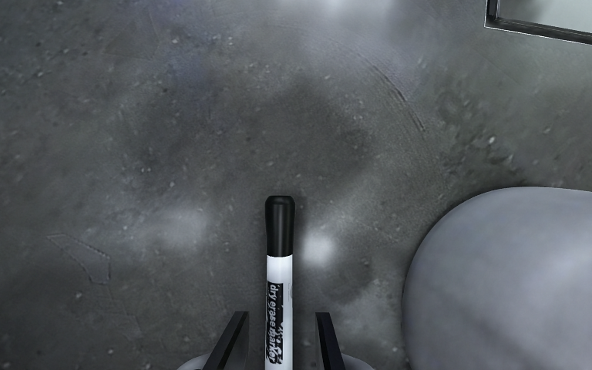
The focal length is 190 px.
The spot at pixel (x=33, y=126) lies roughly 21.0 cm from the fingertips.
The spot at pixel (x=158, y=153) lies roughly 13.4 cm from the fingertips.
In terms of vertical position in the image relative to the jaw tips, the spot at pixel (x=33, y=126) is further up.
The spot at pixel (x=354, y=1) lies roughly 22.2 cm from the fingertips.
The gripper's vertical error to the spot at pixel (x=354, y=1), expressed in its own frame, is 21.6 cm up.
